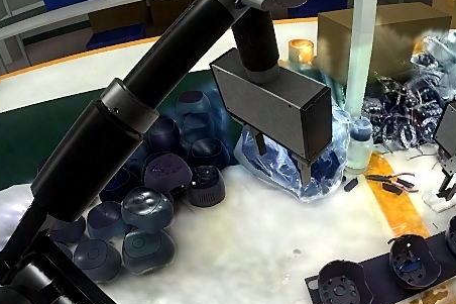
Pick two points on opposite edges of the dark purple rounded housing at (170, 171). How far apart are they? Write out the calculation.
True span ≈ 9.6 cm
Edges: (145, 183), (186, 164)
Apparent span = √((186 − 145)² + (183 − 164)²) = 45 px
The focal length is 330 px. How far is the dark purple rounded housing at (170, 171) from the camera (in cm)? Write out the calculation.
Depth = focal length × true span ÷ apparent span = 330 × 9.6 ÷ 45 = 70.4 cm
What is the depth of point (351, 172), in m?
0.700
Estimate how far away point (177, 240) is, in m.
0.625
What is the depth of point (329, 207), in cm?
63.7
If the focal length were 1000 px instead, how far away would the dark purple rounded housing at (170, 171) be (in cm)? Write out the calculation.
Depth = focal length × true span ÷ apparent span = 1000 × 9.6 ÷ 45 = 213.3 cm
